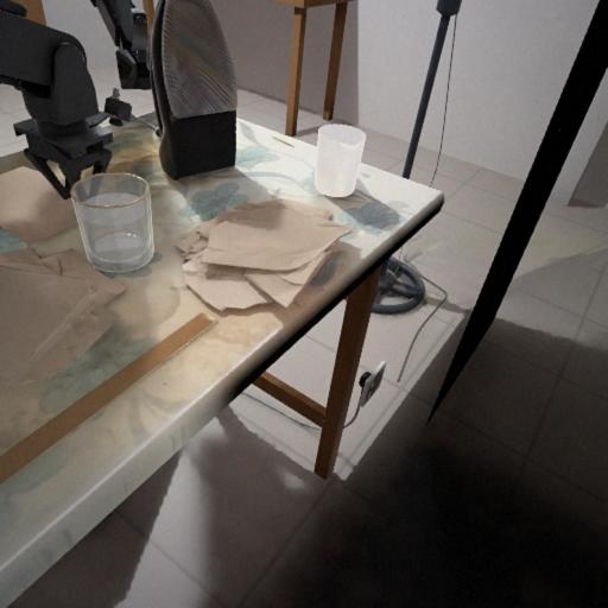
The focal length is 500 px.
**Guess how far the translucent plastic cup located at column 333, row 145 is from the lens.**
Approximately 76.9 cm.

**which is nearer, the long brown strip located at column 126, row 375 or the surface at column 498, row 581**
The closer one is the long brown strip located at column 126, row 375.

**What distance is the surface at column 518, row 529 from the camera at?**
126.6 cm, roughly.

